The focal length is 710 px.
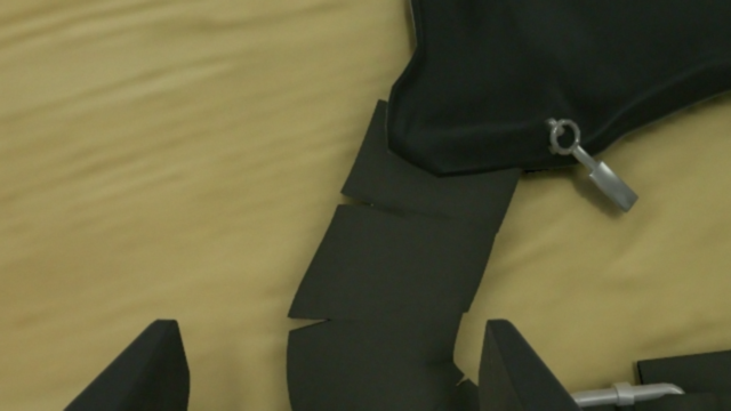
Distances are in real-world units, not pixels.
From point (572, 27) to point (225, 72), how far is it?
8.8cm

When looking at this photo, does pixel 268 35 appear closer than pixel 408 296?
No

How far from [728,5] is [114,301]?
167mm

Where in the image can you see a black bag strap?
(384,309)

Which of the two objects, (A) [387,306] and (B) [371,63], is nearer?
(A) [387,306]

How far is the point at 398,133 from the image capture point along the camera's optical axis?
162 millimetres

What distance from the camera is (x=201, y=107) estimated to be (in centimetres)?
18.1

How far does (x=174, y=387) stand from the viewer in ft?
0.32

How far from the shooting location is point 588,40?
0.17 m

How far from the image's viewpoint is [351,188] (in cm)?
16.7

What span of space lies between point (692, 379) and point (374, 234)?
0.08 meters

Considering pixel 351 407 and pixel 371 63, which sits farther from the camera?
pixel 371 63

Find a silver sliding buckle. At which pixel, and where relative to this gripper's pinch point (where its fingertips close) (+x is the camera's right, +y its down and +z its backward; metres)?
(645,393), offset (0.065, 0.019, -0.048)

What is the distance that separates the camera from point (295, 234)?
0.561 feet

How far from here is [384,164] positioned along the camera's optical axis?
166 mm

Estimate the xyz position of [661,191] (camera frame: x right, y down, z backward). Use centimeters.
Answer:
(7.2, -0.3, -17.2)

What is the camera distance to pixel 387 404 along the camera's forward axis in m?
0.15

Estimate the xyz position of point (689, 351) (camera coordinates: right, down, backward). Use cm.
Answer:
(7.4, 3.3, -16.2)

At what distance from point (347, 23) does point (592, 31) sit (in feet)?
0.20
